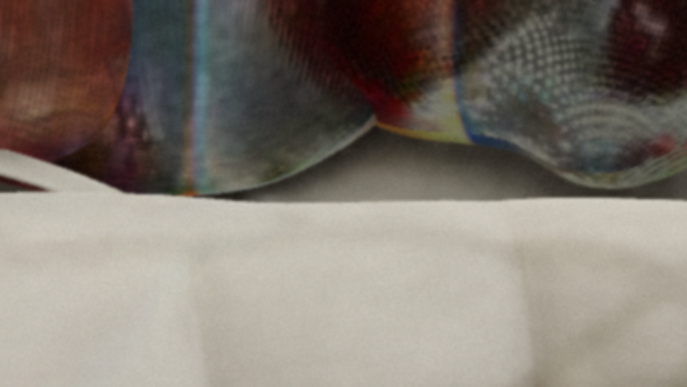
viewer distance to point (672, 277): 548 mm
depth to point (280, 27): 641 mm
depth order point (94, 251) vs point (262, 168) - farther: point (262, 168)
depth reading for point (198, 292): 550 mm
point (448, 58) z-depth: 621 mm
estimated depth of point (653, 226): 557 mm
